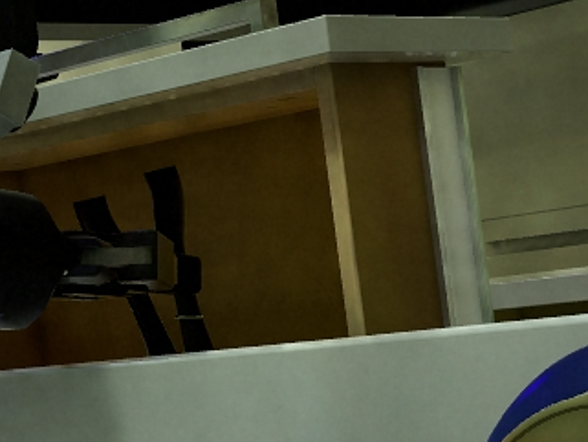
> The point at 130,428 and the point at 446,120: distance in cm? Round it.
~24 cm
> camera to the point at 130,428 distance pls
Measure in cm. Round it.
It's roughly 102 cm from the lens.
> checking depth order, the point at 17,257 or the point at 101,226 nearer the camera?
I'd say the point at 17,257.
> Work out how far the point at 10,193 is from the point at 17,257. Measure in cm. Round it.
Roughly 4 cm.
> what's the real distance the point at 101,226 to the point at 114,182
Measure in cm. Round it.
Roughly 9 cm in a straight line.
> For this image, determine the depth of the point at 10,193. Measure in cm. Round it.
The depth is 103 cm.
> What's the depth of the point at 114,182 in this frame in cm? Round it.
Depth: 127 cm.
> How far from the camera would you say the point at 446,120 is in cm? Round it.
Roughly 107 cm.
